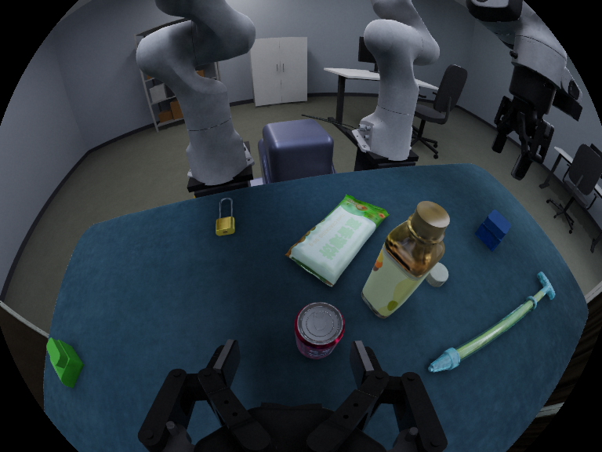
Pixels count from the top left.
Please report the distance between the lens and the blue block at (499, 227). In mm, please.
Answer:
It's 328 mm away.
Judging from the image, how far is the drink bottle at (411, 238) from the red drink can at (315, 333) in mm?
Answer:
About 133 mm apart.
Tell me which of the drink bottle at (411, 238) and the yellow padlock at (223, 227) is more distant from the lens.
Answer:
The yellow padlock is further away.
If you stretched a string from the yellow padlock at (223, 227) straight to the surface at (374, 284), how long would it be in mm?
Answer:
Looks like 281 mm.
Can you tell me whether the surface at (367, 122) or the surface at (228, 364) is closer to the camera?
Answer:
Pretty sure it's the surface at (228, 364).
